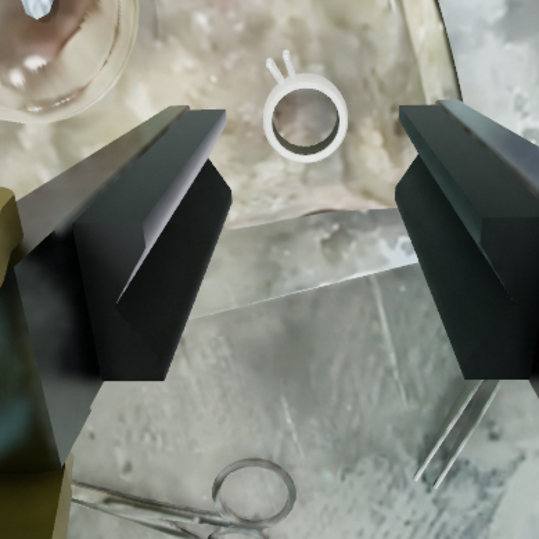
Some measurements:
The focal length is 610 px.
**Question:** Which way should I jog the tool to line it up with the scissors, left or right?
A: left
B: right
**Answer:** A

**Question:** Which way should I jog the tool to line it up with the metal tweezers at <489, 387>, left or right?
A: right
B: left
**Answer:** A

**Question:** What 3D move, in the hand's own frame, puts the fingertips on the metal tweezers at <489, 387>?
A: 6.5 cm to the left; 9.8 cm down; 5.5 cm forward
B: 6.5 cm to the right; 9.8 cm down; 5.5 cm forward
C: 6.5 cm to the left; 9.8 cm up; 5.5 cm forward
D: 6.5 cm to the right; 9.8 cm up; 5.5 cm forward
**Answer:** B

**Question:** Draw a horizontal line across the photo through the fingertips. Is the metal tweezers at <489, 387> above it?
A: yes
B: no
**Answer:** B

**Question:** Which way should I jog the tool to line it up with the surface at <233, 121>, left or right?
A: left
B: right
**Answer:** A

